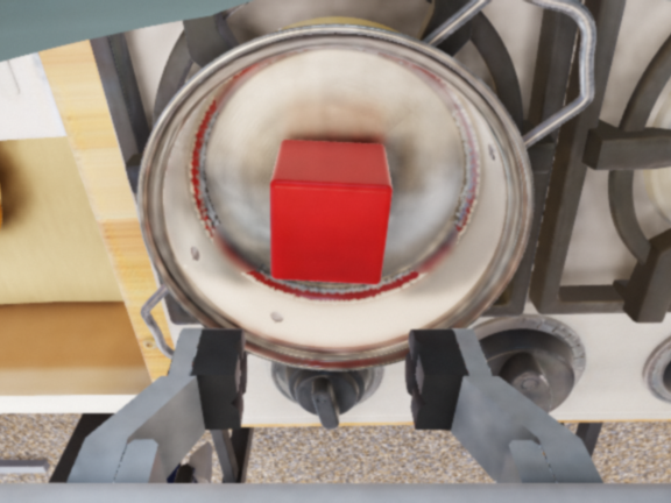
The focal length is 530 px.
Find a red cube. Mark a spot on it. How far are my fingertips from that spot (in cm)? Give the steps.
Where the fingertips would meet: pixel (326, 344), depth ≈ 13.2 cm
Red cube: pixel (326, 233), depth ≈ 13.3 cm
Forward = object depth - fingertip depth = 13.3 - 13.2 = 0.1 cm
Right of the fingertips ≈ 0.0 cm
Down from the fingertips ≈ -2.8 cm
Total distance = √(forward² + right² + down²) = √(0.1² + 0.0² + (-2.8)²) = 2.8 cm
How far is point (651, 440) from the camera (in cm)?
106.3
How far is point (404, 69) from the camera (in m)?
0.14
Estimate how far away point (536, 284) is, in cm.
19.5
